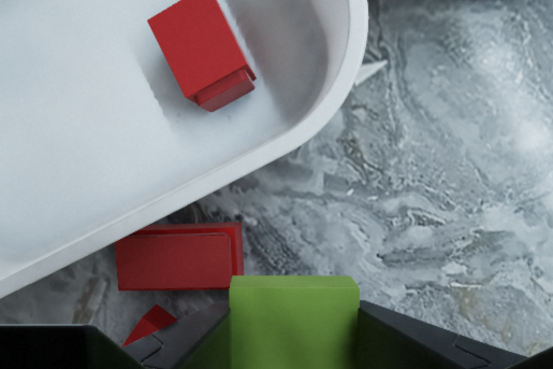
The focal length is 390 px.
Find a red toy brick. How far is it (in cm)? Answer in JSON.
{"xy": [205, 82], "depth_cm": 17.4}
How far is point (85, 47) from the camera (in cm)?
21.2
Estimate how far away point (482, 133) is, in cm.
19.5
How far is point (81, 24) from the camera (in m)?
0.211
